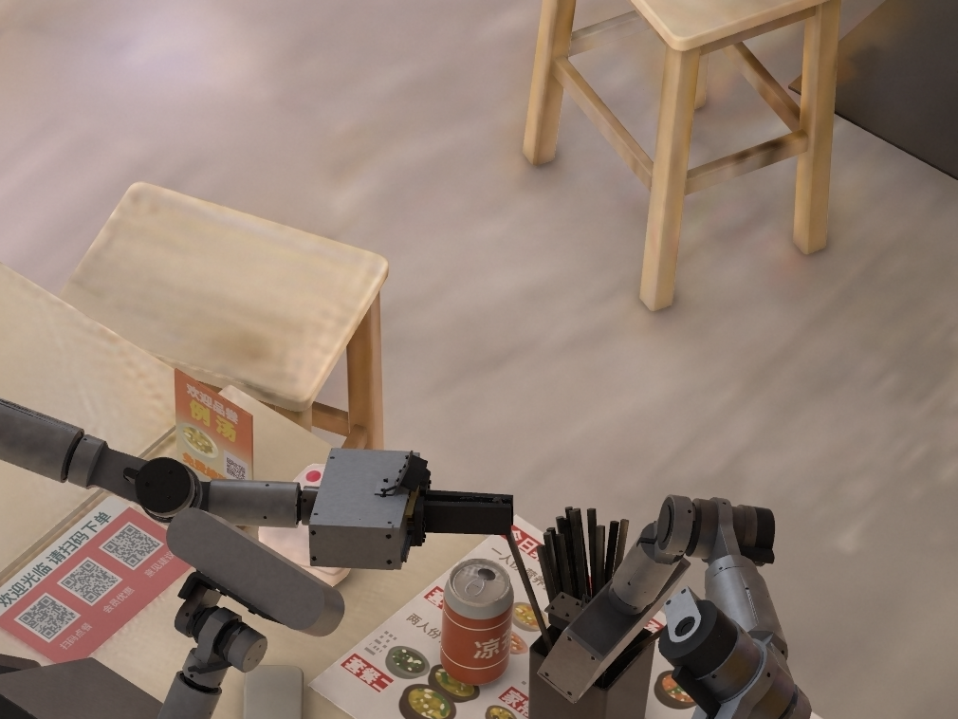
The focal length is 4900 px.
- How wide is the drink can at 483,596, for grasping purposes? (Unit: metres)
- 0.07m wide.
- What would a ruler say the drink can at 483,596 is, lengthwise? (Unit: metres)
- I'd put the drink can at 483,596 at 0.12m.
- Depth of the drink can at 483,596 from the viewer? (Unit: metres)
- I'd estimate 4.54m.
